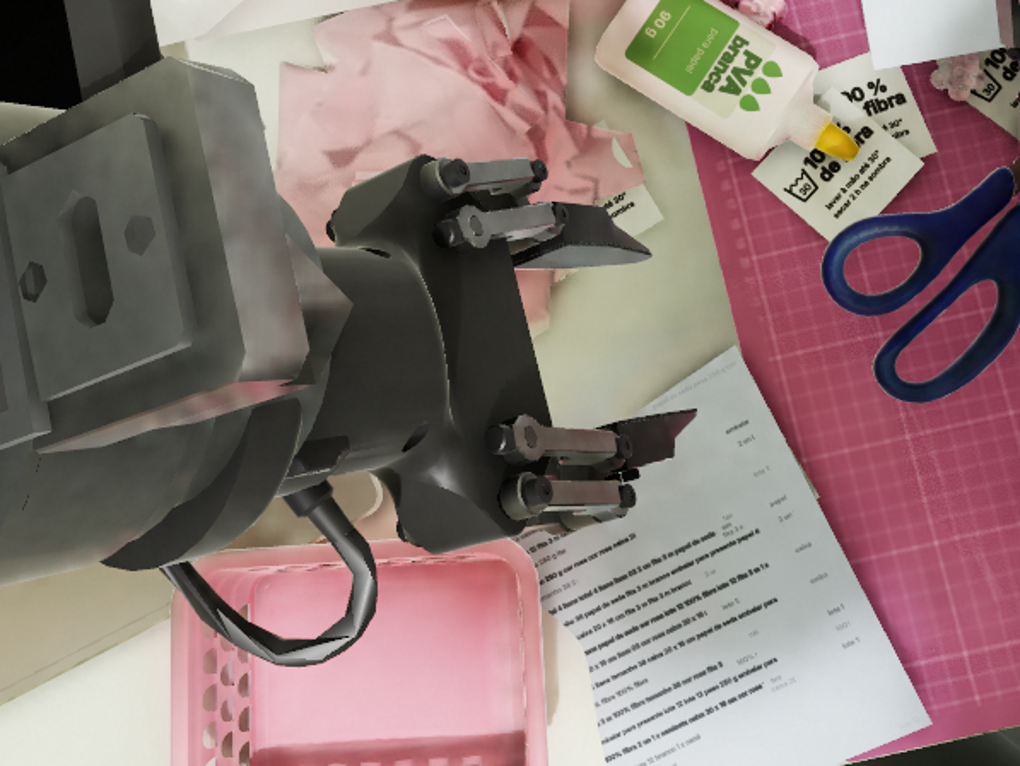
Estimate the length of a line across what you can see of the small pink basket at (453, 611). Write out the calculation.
Actual size: about 16.0 cm
Edge pixels: (170, 709), (544, 690)
Size in the image = sqrt((544 - 170)^2 + (709 - 690)^2) = 374 px
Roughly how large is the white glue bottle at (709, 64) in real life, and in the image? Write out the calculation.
Actual size: about 11.6 cm
Edge pixels: (620, 8), (821, 134)
Size in the image = sqrt((821 - 620)^2 + (134 - 8)^2) = 237 px
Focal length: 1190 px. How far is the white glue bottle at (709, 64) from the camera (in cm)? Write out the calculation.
Distance = focal length * actual size / size in the image = 1190 * 11.6 / 237 = 58.2 cm
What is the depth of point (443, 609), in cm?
57.0
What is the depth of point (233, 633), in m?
0.237
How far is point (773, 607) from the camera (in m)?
0.554
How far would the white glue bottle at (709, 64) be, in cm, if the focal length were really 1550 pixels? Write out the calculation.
Distance = focal length * actual size / size in the image = 1550 * 11.6 / 237 = 75.9 cm
